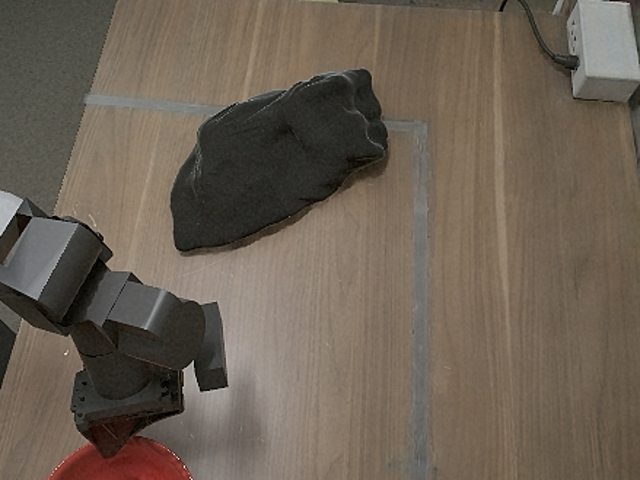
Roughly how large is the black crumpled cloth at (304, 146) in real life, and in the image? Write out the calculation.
Actual size: about 28.8 cm
Endpoints: (170, 196), (381, 119)
Size in pixels = sqrt((381 - 170)^2 + (196 - 119)^2) = 225 px
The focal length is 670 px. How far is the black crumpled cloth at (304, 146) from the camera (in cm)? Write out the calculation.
Distance from the camera = focal length * actual size / size in pixels = 670 * 28.8 / 225 = 85.8 cm
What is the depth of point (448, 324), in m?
0.764
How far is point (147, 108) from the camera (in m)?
0.919
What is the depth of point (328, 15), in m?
0.981
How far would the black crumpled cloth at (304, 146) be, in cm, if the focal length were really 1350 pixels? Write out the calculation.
Distance from the camera = focal length * actual size / size in pixels = 1350 * 28.8 / 225 = 172.8 cm
